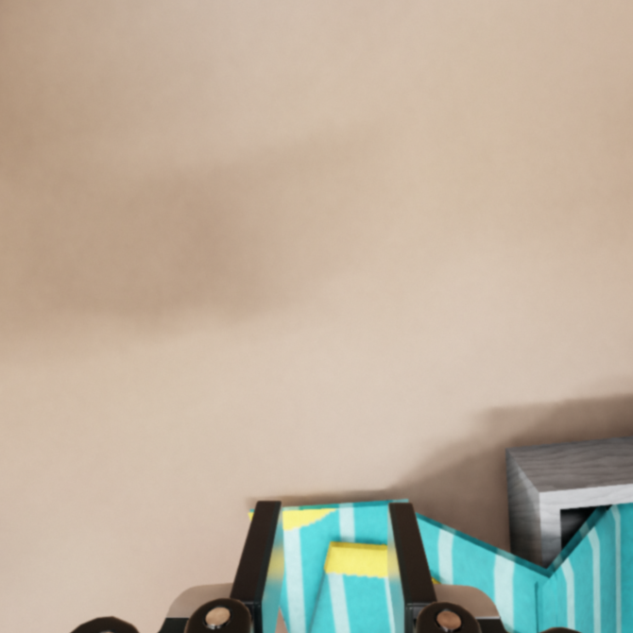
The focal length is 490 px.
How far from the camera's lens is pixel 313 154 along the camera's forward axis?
209 mm

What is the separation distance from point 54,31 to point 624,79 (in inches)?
9.58

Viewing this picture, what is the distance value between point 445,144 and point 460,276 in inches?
2.31

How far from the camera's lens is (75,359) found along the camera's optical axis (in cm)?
23.1

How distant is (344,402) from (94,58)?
7.31 inches

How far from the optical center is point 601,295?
21.6cm

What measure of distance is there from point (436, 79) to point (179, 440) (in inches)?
7.88

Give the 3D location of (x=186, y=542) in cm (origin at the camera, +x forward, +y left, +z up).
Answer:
(24.7, 6.2, -10.9)

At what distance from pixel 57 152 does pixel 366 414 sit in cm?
18.0

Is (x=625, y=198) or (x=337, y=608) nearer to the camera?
(x=625, y=198)

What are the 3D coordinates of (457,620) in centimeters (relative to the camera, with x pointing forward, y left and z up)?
(9.2, -2.6, -5.6)

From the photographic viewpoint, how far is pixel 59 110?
0.21 m

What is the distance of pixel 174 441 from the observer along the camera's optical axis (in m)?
0.24

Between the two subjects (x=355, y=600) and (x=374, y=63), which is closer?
(x=374, y=63)

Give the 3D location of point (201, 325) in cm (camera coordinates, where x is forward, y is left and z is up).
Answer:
(22.6, 5.2, -0.3)

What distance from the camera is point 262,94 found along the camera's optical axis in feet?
0.67

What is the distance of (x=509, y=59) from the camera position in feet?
0.65

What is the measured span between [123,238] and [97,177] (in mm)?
28

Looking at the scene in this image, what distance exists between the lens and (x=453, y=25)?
197 millimetres

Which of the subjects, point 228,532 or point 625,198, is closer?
point 625,198

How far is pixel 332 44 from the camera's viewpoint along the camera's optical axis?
0.658ft
